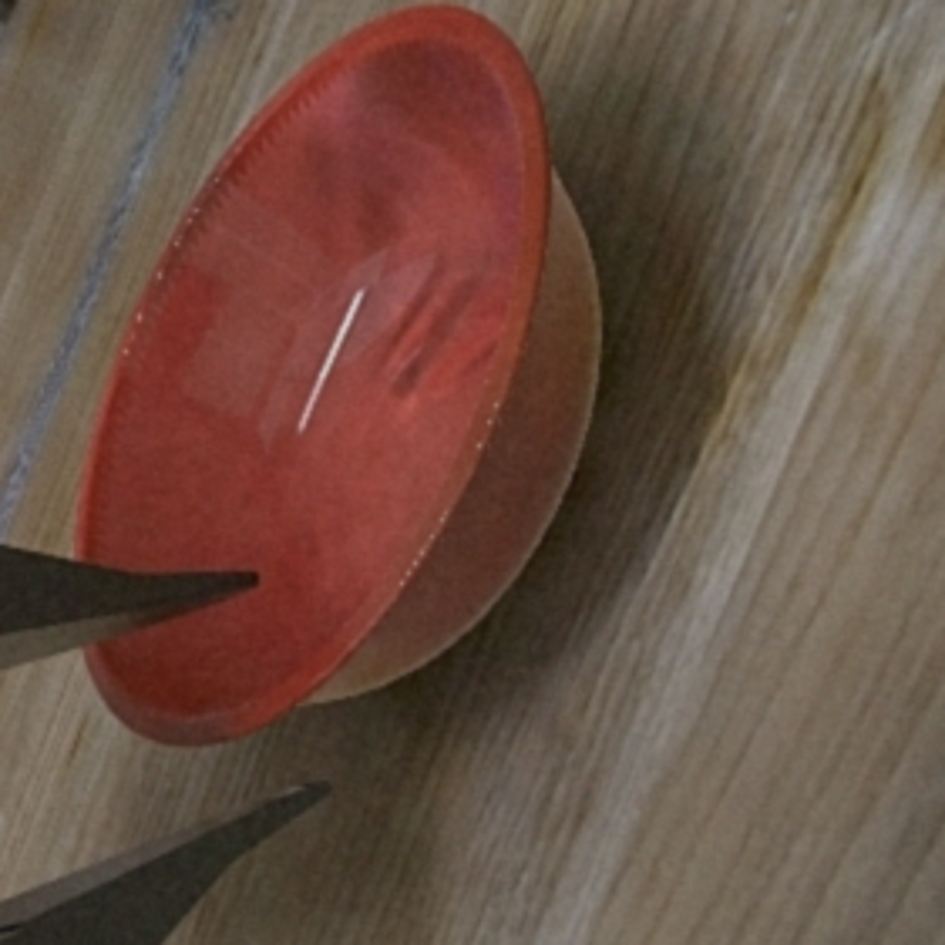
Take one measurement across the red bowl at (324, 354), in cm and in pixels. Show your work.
Physical size ~ 14.8 cm
Opposite edges: (211, 746), (499, 27)
Size in pixels = sqrt((499 - 211)**2 + (746 - 27)**2) = 775 px
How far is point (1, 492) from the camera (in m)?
0.555
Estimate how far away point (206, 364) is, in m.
0.369
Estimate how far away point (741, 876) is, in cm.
23.5
